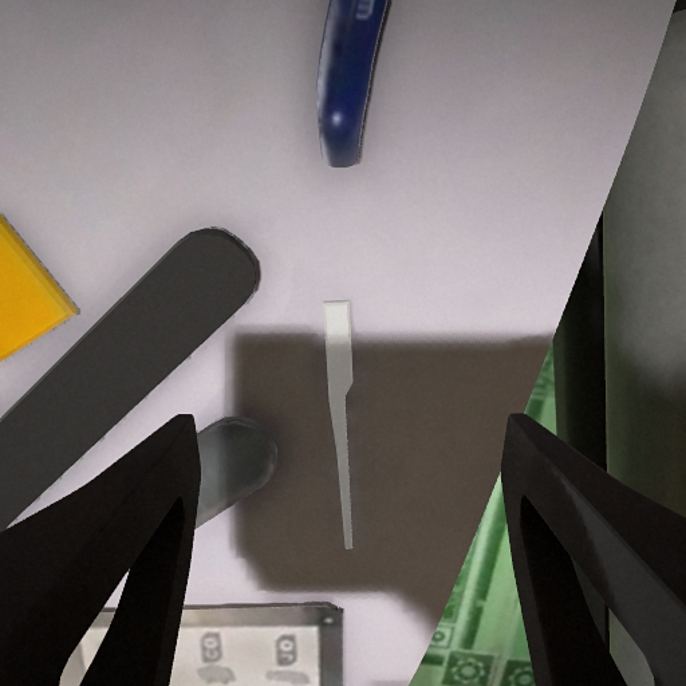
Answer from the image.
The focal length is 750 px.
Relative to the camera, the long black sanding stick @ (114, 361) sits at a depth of 0.179 metres.
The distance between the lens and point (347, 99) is 0.155 metres.
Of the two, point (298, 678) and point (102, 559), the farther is point (298, 678).
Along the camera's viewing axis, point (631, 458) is 0.362 metres out.
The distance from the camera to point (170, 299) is 0.174 metres.
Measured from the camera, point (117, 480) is 0.099 metres away.
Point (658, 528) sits 0.085 metres from the camera.
